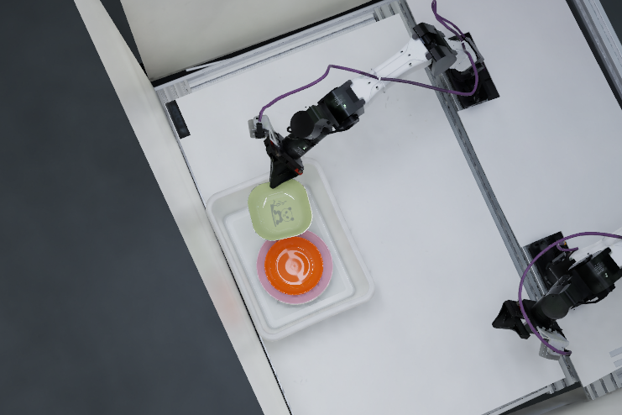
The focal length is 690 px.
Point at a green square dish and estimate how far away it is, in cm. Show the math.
Location: (292, 204)
Edges: (250, 216), (309, 202)
Apparent span = √((309 - 250)² + (216 - 202)²) = 61 px
Actual span ≈ 14.4 cm
Distance from the camera = focal length · actual span / apparent span = 690 · 14.4 / 61 = 162.9 cm
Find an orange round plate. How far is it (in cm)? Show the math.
Location: (303, 269)
Edges: (264, 265), (323, 265)
Apparent span = 323 - 264 = 59 px
Actual span ≈ 15.2 cm
Distance from the camera = focal length · actual span / apparent span = 690 · 15.2 / 59 = 177.8 cm
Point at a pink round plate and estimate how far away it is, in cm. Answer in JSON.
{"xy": [263, 281], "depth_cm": 178.8}
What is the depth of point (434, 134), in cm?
189.2
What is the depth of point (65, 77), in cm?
264.8
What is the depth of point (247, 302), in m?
1.672
